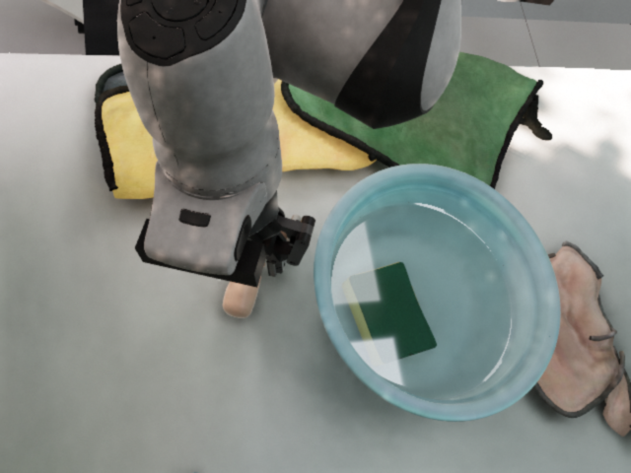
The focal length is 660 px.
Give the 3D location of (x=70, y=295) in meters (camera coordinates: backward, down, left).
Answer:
(-0.632, 0.056, 0.234)

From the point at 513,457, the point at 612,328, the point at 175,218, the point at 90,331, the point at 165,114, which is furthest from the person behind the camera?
the point at 612,328

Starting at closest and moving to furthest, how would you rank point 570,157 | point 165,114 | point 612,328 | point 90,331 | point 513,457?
point 165,114
point 90,331
point 513,457
point 612,328
point 570,157

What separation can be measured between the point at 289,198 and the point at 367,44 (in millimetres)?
359

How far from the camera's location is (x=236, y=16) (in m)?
0.345

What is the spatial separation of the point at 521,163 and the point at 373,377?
15.99 inches

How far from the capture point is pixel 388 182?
66.5cm

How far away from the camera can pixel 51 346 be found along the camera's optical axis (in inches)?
24.04

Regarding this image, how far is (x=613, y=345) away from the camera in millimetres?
784

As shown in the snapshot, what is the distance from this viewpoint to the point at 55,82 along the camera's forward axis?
0.709 meters

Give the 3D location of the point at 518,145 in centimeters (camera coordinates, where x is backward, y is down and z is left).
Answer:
(-85.8, -11.8, -26.3)

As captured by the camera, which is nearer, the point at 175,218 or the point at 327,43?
the point at 327,43

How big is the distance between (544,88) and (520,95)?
8.9 cm

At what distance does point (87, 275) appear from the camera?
2.111ft

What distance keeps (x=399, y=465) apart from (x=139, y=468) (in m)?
0.252

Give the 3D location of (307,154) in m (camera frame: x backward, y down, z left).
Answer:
(-0.731, -0.091, 0.009)

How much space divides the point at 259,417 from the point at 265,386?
0.030 m

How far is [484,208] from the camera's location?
2.293ft

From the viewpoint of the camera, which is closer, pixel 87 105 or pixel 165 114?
pixel 165 114

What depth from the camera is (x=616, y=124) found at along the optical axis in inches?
36.29

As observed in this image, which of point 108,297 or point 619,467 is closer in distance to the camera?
point 108,297

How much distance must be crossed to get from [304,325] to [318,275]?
0.336 ft

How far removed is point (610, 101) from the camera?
0.936 m
